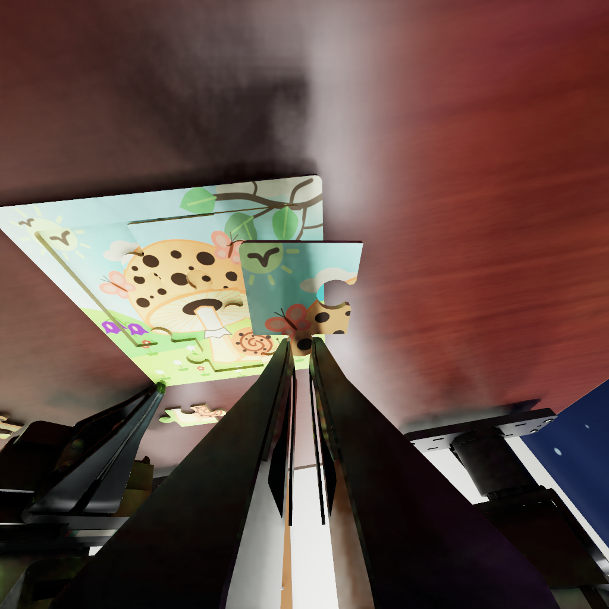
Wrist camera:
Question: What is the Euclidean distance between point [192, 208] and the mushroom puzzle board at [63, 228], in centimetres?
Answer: 6 cm.

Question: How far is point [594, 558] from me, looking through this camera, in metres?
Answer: 0.18 m.

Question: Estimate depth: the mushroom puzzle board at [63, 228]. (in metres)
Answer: 0.10 m.

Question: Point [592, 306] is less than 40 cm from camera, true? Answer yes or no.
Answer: Yes.

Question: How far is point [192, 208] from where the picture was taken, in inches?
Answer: 4 in.

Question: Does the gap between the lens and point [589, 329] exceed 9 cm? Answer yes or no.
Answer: Yes.

